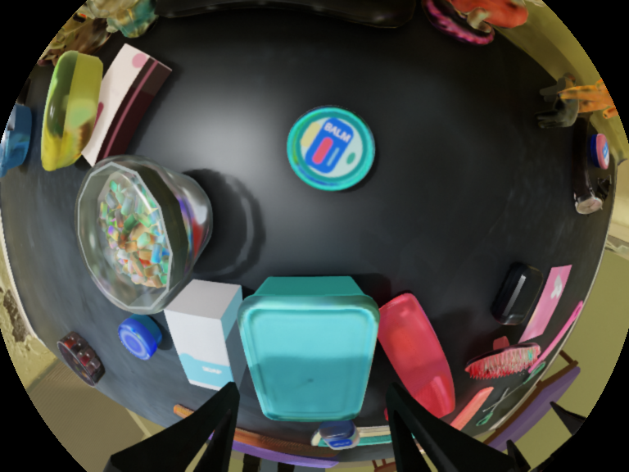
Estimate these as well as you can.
less depth (the teal lidded container seen at (328,347) vs the small black case seen at (518,301)) - the teal lidded container
camera depth of the white maroon small box seen at (123,99) - 3.2 inches
depth reading for the teal plastic box seen at (299,289) - 4.5 inches
the small round tin seen at (336,142) camera distance - 4.1 inches
lens-to-spot at (446,377) distance - 6.2 inches
